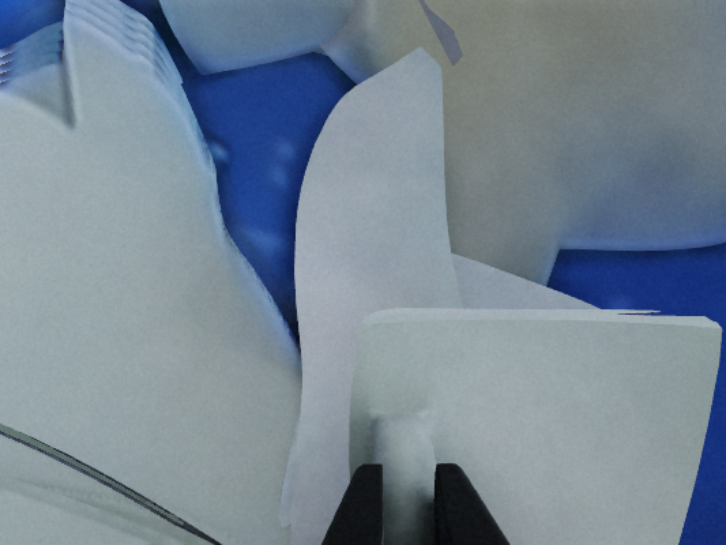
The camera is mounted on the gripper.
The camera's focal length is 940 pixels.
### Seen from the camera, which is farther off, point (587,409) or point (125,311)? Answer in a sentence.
My answer is point (125,311).

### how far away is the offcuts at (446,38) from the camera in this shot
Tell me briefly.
38.0 cm or so.

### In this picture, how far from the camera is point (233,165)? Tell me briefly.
Estimated at 38.3 cm.

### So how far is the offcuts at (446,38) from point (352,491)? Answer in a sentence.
I'd say 29.4 cm.

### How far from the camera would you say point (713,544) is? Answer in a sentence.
The camera is 34.5 cm from point (713,544).

